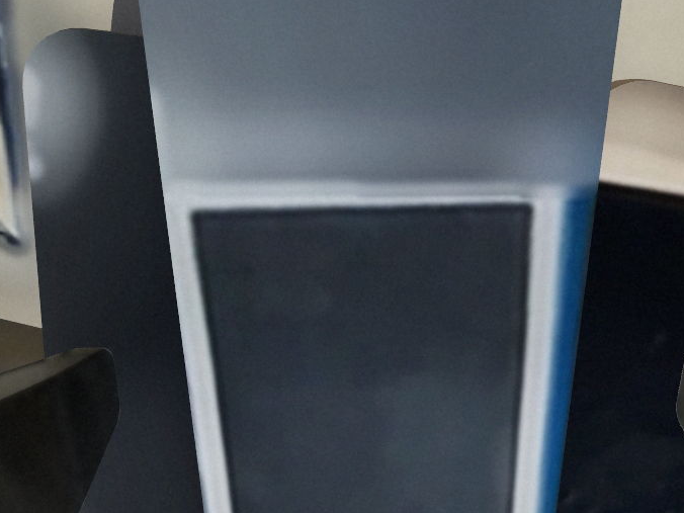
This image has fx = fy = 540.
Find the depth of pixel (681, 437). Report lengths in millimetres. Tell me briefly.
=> I'd say 109 mm.
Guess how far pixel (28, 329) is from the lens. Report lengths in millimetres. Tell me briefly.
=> Its depth is about 110 mm.
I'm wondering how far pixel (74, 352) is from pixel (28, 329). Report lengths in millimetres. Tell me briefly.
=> About 52 mm, straight-line.
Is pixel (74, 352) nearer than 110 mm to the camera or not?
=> yes
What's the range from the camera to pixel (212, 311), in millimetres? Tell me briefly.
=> That's 81 mm.
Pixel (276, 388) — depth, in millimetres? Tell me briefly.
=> Depth: 85 mm.
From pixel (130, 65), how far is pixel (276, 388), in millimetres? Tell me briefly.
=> ~54 mm
